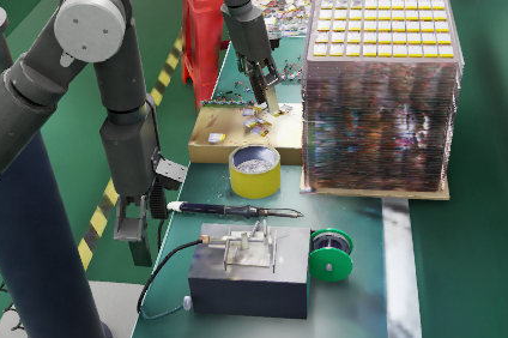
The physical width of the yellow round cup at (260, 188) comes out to 8.5 cm.
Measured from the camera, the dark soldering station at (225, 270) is 86.5 cm away.
